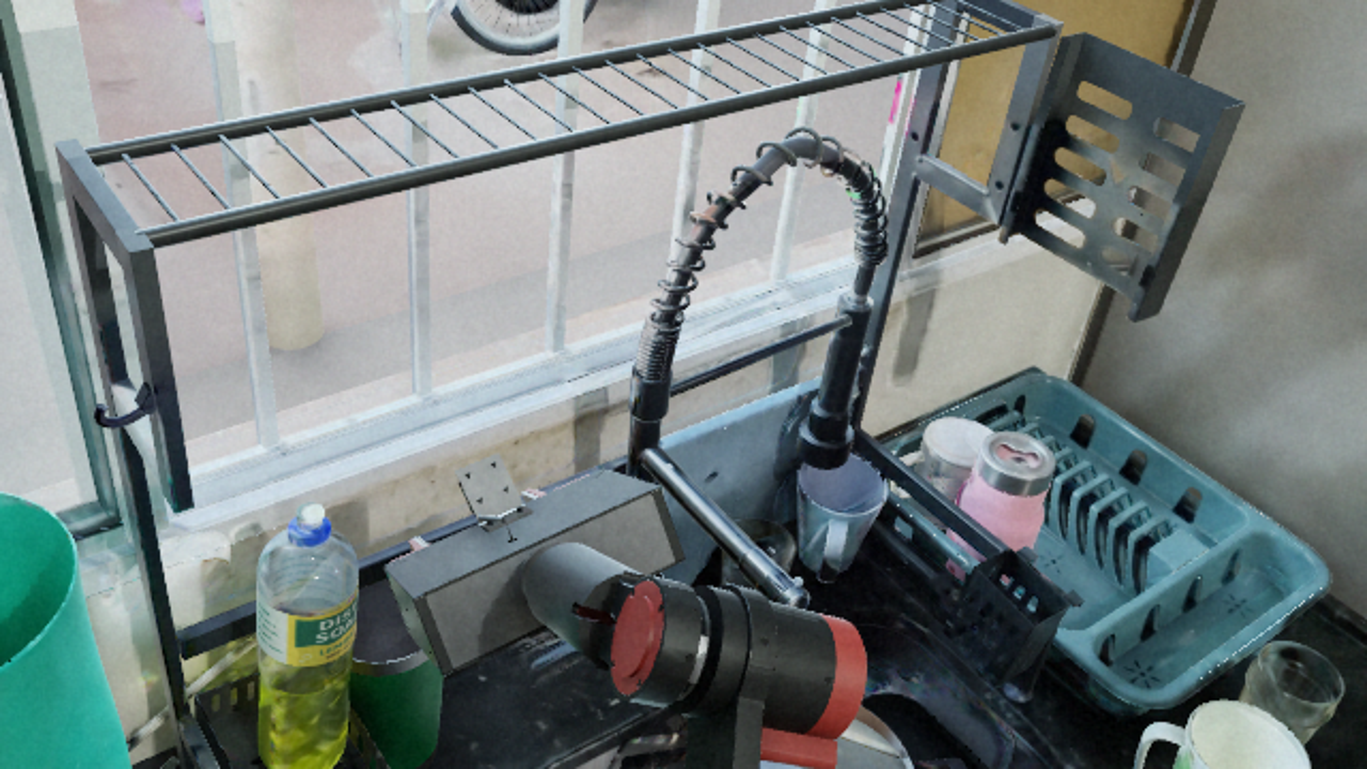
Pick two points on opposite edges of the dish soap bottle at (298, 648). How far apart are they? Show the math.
Real span ≈ 5.9 cm
Opposite edges: (258, 648), (354, 648)
Span in pixels = 354 - 258 = 96 px
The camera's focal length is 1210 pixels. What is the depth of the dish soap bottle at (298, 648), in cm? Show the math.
Depth = focal length × real span / span in pixels = 1210 × 5.9 / 96 = 74.4 cm
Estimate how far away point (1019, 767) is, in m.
1.111
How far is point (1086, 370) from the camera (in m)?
1.498
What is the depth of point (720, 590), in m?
0.506
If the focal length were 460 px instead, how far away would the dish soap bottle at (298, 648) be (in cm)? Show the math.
Depth = focal length × real span / span in pixels = 460 × 5.9 / 96 = 28.3 cm
